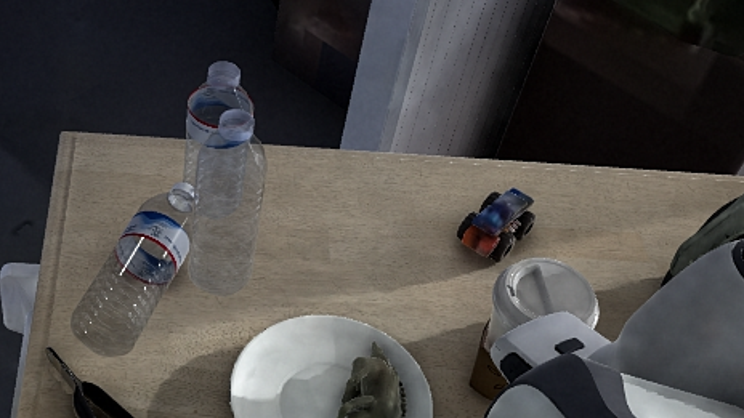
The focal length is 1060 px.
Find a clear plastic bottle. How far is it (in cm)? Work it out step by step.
Pixel: (119, 277)
Edges: (110, 254), (168, 288)
Span in the image = sqrt((168 - 110)^2 + (288 - 254)^2) = 67 px
Physical span ≈ 6.2 cm
Depth = focal length * physical span / span in the image = 1060 * 6.2 / 67 = 98.1 cm
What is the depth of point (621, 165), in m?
1.805
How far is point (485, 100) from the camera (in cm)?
198.0
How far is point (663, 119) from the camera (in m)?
1.703
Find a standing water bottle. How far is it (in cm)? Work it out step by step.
Pixel: (226, 269)
Edges: (192, 209), (259, 218)
Span in the image = sqrt((259 - 192)^2 + (218 - 209)^2) = 68 px
Physical span ≈ 6.1 cm
Depth = focal length * physical span / span in the image = 1060 * 6.1 / 68 = 95.1 cm
